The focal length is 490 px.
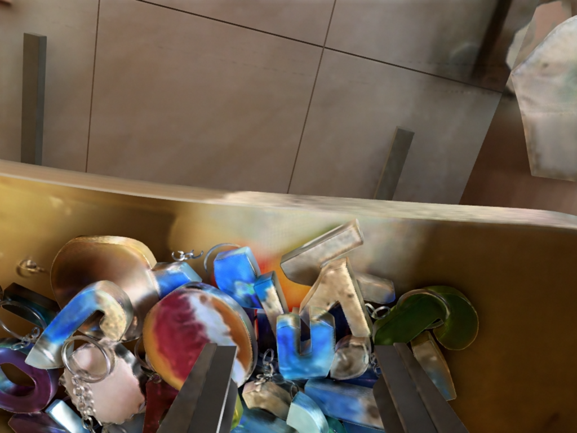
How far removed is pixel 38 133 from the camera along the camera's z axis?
953 mm

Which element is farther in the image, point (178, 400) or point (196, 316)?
point (196, 316)

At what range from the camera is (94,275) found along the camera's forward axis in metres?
0.227

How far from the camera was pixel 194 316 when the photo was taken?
0.713 ft

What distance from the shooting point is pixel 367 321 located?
213mm

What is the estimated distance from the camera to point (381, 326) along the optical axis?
21.7cm

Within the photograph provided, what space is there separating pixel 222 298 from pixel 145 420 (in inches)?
3.07

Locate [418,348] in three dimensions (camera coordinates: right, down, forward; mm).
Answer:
(59, 60, 223)

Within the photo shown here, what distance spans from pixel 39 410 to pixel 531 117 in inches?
22.06

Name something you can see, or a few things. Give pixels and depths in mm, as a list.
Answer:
- round pink charm (94, 366): 238 mm

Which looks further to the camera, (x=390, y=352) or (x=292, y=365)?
(x=292, y=365)

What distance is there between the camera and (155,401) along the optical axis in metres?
0.234

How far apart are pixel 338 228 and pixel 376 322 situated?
0.157 ft

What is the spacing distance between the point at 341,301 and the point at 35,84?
0.897m

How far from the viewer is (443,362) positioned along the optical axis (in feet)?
0.736

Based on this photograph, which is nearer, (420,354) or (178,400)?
(178,400)

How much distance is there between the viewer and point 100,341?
23.6cm

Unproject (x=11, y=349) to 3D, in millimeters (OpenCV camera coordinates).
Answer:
(-138, 66, 247)
